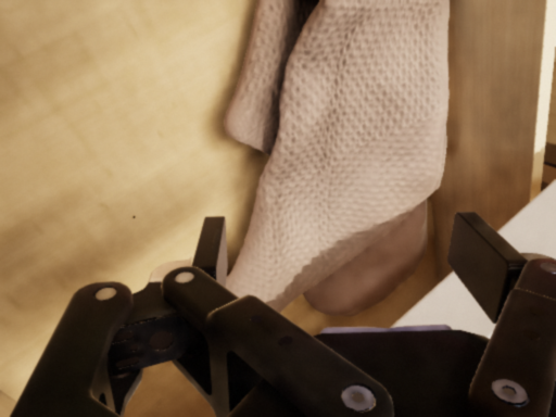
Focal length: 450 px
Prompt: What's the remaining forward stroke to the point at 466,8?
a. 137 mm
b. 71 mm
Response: a

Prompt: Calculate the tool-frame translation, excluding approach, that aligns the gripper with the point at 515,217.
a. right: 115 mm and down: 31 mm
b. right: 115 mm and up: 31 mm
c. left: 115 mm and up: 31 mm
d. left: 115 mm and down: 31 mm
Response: a

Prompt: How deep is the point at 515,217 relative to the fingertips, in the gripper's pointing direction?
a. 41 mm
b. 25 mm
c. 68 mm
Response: c

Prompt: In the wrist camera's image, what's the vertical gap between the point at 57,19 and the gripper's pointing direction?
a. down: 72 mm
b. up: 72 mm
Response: b

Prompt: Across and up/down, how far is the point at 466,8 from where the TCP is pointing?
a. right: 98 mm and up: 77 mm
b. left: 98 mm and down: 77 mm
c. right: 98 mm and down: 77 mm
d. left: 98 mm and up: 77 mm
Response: a

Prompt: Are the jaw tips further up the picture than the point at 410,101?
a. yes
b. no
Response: b

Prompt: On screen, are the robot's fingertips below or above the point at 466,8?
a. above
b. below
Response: b

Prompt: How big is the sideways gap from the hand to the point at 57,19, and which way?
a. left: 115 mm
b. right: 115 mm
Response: a

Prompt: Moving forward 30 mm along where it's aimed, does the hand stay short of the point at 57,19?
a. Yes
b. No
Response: a

